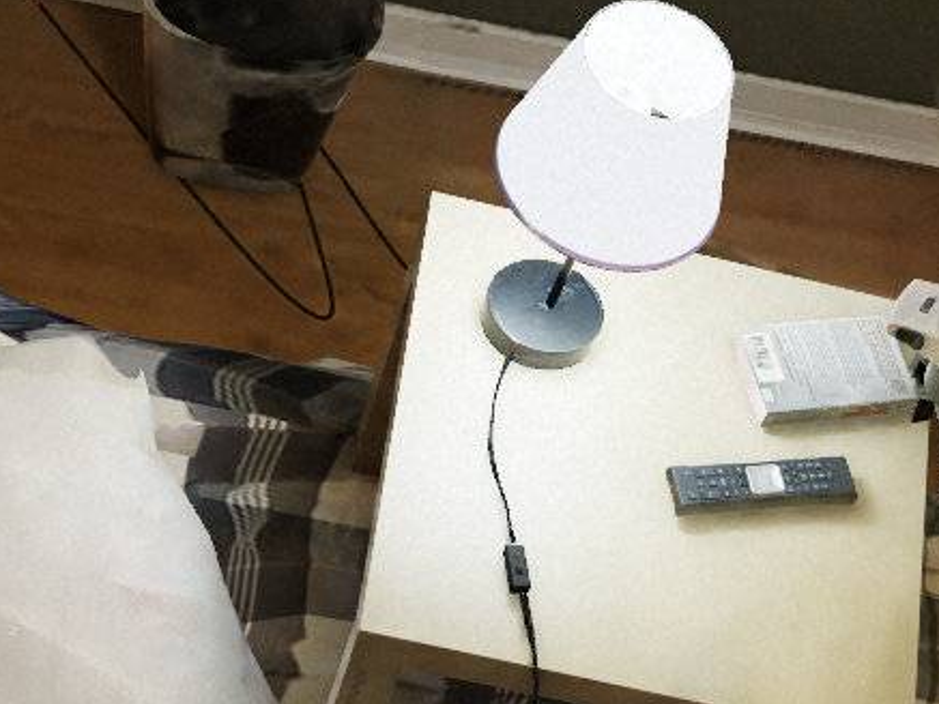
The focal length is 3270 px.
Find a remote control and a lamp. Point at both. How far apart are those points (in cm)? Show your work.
Remote control: at (712, 494), depth ~ 324.5 cm
Lamp: at (591, 155), depth ~ 301.3 cm
Offset in the image plane ~ 32.8 cm
Depth offset = 324.5 - 301.3 = 23.2 cm
Straight-line distance = sqrt(offset in the image plane**2 + depth offset**2) = sqrt(32.8**2 + 23.2**2) = 40.2 cm
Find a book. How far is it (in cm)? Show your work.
Location: (862, 378)
Edges: (741, 377), (904, 363)
Size in pixels = sqrt((904 - 741)**2 + (377 - 363)**2) = 164 px
Physical size ~ 17.5 cm
Distance from the camera = focal length * physical size / size in pixels = 3270 * 17.5 / 164 = 348.9 cm
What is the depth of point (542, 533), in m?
3.200
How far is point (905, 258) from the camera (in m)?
4.989
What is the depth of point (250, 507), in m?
3.642
